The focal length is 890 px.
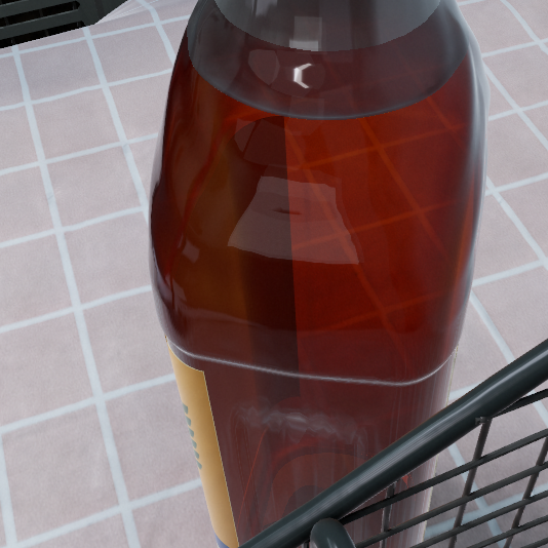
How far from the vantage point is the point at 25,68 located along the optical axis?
490 mm

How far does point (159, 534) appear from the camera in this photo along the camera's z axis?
1.042ft

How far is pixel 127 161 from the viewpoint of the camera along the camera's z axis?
438 mm

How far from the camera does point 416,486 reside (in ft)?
0.382

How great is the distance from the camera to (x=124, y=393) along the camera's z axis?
0.355 metres

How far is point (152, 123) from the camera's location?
1.497 ft

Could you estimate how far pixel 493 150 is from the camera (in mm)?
433

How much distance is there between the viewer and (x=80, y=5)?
2.118 feet

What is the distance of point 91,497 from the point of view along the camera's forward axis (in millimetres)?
328
